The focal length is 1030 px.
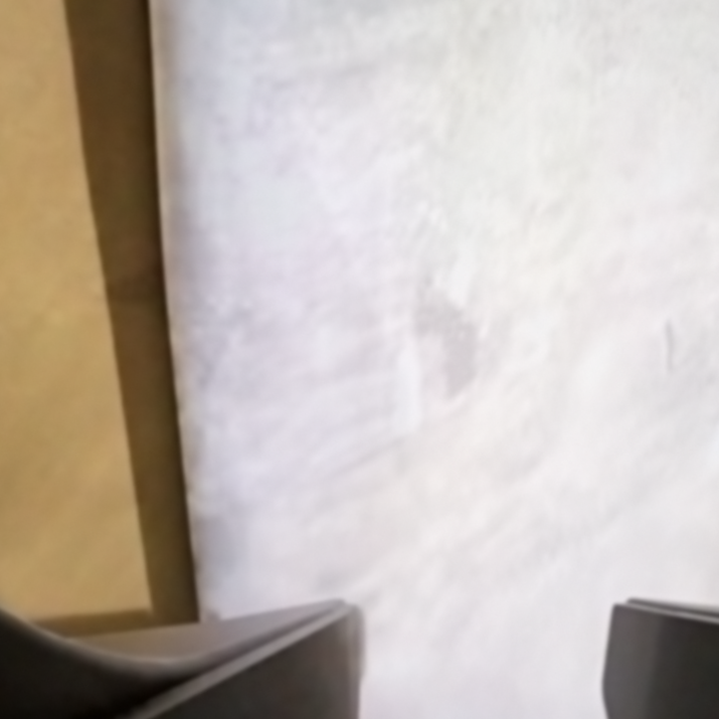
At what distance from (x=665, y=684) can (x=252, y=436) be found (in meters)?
0.05

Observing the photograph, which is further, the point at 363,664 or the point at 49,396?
the point at 363,664

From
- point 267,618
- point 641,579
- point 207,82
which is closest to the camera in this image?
point 267,618

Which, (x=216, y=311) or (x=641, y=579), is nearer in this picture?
(x=216, y=311)

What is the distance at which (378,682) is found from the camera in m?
0.14

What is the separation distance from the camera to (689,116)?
0.15 m

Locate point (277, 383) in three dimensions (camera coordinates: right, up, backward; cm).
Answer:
(-0.8, -0.2, -10.2)

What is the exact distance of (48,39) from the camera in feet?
0.30

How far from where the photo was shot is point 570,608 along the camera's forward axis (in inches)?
6.39

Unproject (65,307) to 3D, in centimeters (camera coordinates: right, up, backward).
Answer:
(-2.9, 0.5, -10.2)

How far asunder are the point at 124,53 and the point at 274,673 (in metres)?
0.07

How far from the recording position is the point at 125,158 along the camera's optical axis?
0.330ft

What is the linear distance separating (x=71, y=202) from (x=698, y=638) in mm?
67

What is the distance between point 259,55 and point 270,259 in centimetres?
1.9

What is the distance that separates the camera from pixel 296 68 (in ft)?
0.28

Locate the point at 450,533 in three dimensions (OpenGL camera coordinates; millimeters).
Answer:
(12, -22, -133)

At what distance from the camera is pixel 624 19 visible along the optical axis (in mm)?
126

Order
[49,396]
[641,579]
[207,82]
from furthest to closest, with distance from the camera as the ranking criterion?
[641,579]
[49,396]
[207,82]

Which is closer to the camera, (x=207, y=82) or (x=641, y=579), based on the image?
(x=207, y=82)

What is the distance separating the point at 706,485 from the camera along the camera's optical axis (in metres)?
0.18

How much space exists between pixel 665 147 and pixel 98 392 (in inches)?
3.49

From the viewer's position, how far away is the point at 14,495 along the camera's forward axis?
107mm

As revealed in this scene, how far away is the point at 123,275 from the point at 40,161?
0.049 feet
